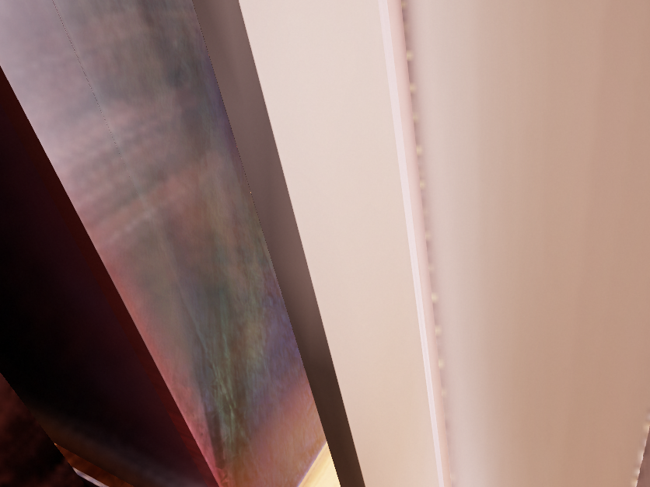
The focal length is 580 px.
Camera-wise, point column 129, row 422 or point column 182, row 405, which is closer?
point column 182, row 405

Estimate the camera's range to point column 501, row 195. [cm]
25.3 centimeters

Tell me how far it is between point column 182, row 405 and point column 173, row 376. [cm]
5.6 centimeters

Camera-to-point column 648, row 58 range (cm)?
19.3 centimeters

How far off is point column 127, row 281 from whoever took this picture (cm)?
72.6 centimeters

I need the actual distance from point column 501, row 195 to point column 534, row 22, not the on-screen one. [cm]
7.5 centimeters

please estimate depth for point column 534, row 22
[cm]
20.4 centimeters

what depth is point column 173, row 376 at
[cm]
82.6 centimeters

